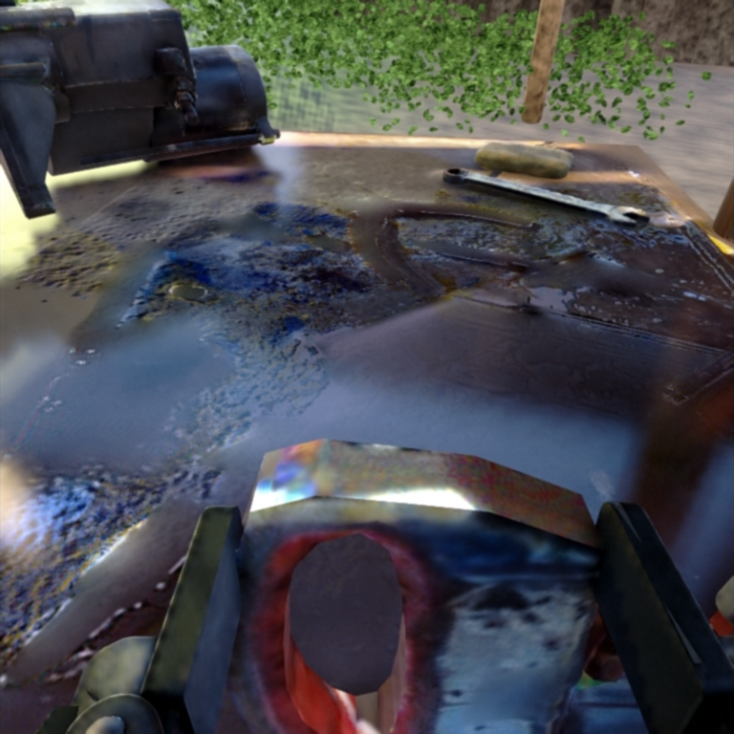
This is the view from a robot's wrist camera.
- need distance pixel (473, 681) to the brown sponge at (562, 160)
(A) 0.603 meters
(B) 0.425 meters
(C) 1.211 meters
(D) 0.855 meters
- (A) 0.603 meters
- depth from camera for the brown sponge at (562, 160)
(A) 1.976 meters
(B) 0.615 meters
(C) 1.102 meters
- (B) 0.615 meters
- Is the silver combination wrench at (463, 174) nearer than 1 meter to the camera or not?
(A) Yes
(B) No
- (A) Yes
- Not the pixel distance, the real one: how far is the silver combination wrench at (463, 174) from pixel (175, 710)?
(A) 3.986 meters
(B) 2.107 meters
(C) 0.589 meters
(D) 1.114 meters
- (C) 0.589 meters
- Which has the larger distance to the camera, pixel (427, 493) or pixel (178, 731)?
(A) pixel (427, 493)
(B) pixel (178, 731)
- (A) pixel (427, 493)
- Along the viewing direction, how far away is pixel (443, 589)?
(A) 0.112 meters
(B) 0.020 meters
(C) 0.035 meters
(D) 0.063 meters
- (A) 0.112 meters
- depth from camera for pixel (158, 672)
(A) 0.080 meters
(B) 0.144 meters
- (A) 0.080 meters
